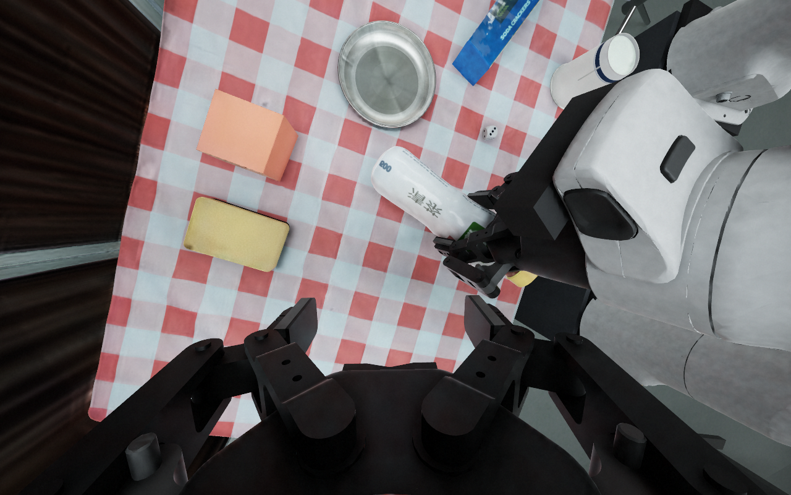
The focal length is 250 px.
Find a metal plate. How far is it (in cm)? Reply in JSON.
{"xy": [399, 94], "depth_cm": 36.7}
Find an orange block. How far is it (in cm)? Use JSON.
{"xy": [238, 129], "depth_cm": 27.5}
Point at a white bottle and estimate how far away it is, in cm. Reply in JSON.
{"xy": [427, 205], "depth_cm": 27.7}
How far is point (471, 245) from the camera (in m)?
0.238
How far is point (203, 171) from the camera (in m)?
0.331
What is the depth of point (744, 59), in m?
0.372
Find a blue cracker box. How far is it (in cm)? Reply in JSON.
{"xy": [499, 36], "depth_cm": 33.7}
